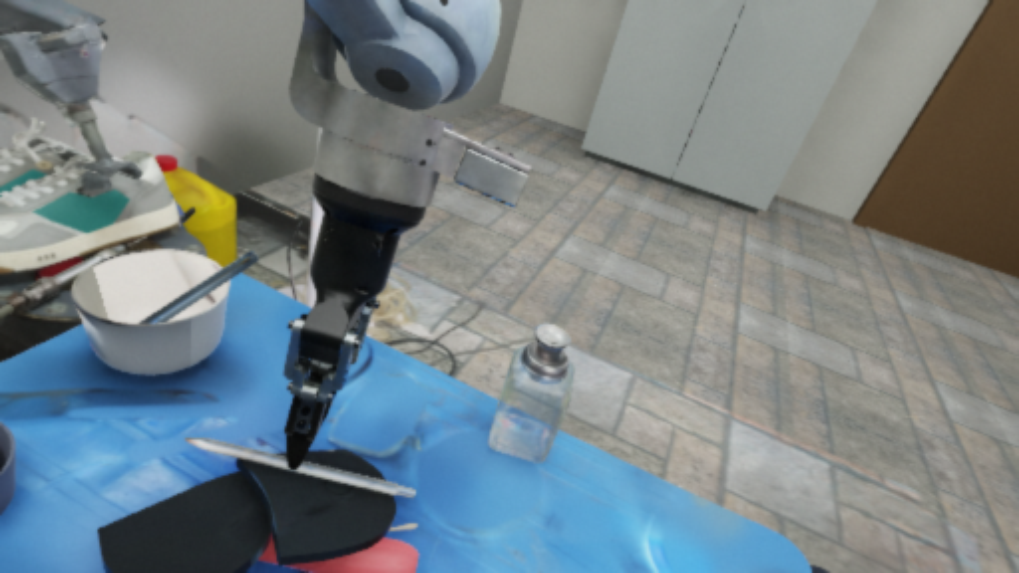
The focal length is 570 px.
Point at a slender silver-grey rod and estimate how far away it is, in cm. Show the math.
Pixel: (239, 450)
Endpoints: (185, 439), (415, 494)
Span in pixels = √((415 - 185)² + (494 - 439)²) = 236 px
Actual span ≈ 16.2 cm
Distance = focal length × actual span / span in pixels = 570 × 16.2 / 236 = 39.1 cm
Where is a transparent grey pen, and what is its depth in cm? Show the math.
Pixel: (235, 271)
Endpoints: (159, 318), (256, 253)
Span in pixels = √((256 - 159)² + (318 - 253)²) = 117 px
Actual span ≈ 9.2 cm
Distance = focal length × actual span / span in pixels = 570 × 9.2 / 117 = 44.8 cm
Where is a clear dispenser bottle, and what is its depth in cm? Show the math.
Pixel: (514, 422)
Endpoints: (499, 395), (565, 415)
Span in pixels = √((565 - 499)² + (415 - 395)²) = 69 px
Actual span ≈ 5.4 cm
Distance = focal length × actual span / span in pixels = 570 × 5.4 / 69 = 44.6 cm
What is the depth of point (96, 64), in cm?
60.4
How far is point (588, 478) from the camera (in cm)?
48.7
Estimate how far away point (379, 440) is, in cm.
46.8
